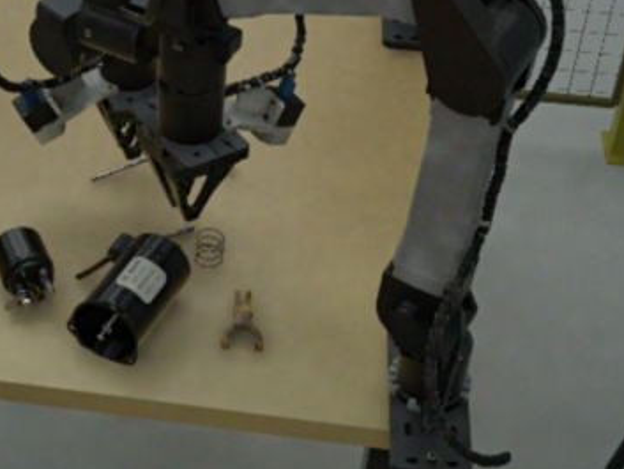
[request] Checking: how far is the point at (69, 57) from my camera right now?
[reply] Approximately 1.52 m.
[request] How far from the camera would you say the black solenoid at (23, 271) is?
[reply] Approximately 1.55 m.
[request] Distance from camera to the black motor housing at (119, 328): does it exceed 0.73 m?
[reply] Yes.
